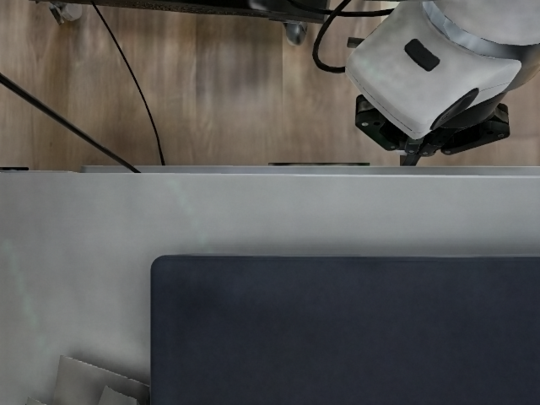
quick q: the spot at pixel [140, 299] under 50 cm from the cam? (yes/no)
Yes.
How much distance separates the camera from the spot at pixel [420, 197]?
That's 22.5 cm.
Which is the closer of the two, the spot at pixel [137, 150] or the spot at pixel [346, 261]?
The spot at pixel [346, 261].
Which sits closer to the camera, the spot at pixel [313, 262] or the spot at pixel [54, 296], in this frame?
The spot at pixel [313, 262] is nearer.
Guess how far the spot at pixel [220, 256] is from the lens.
The camera is 20.9 cm from the spot at pixel [220, 256].
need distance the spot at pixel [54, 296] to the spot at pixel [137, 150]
Somewhere around 73.0 cm.
